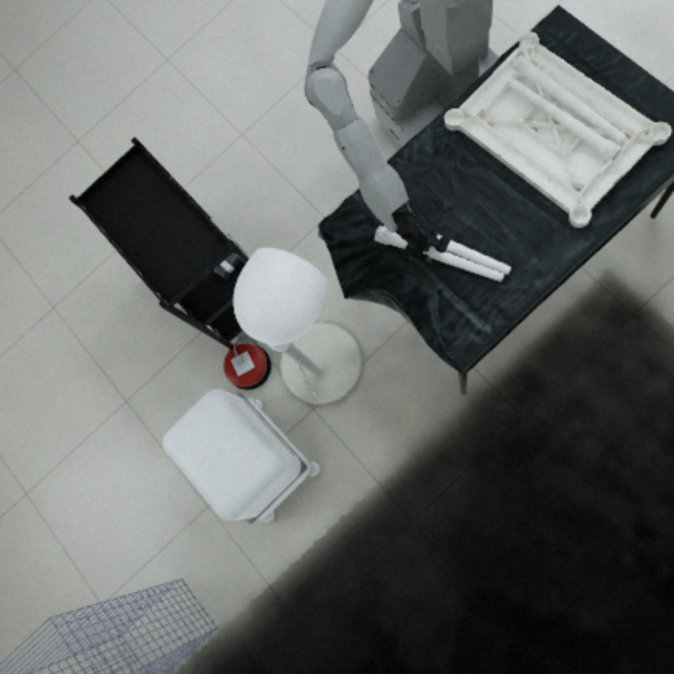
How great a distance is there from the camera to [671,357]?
112.60 inches

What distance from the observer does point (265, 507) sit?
2.741 metres

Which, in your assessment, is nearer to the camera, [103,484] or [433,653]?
[433,653]

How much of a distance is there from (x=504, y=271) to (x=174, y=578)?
1.850 meters

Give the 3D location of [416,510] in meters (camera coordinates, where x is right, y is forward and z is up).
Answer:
(0.310, 2.909, -0.684)

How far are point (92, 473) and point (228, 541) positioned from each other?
0.689 meters

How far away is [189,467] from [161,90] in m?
1.965

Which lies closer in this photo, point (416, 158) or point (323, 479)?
point (416, 158)

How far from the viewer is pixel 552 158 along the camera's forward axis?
2.326 meters

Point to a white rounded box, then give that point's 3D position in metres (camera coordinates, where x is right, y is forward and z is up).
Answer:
[230,437], at (-0.370, 2.523, -0.347)

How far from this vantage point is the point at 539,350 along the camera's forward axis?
295.1 centimetres

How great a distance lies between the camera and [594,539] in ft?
9.111

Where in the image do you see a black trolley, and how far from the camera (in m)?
(124, 192), 2.608 m

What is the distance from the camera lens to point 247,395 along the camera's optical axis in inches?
123.08

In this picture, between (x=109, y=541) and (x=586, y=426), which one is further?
(x=109, y=541)

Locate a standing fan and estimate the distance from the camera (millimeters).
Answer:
[278, 318], 2160 millimeters

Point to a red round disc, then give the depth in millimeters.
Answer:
(250, 374), 3047 millimeters

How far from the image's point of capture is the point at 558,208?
7.519ft

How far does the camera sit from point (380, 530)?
2917 mm

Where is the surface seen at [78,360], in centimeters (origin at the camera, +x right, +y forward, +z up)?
(-118.2, 330.0, -10.6)

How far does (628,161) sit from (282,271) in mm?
1133
